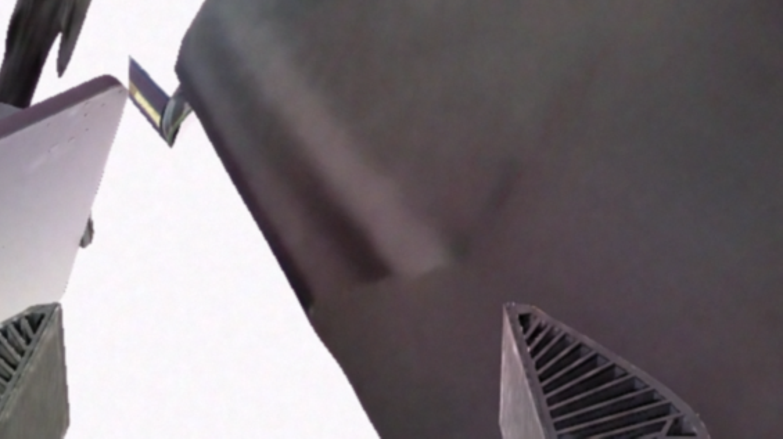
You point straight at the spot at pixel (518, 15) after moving 7 centimeters to the right and 2 centimeters up.
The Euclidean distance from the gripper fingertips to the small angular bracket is 37 centimeters.
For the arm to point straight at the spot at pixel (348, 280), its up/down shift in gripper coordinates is 8 centimeters down.
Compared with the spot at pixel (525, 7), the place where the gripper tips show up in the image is lower.
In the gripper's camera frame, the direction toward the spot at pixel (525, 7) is up.
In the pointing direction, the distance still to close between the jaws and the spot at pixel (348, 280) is 16 centimeters.
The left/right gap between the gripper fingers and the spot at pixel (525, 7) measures 7 centimeters to the right.
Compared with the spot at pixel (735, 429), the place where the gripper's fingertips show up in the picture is higher.
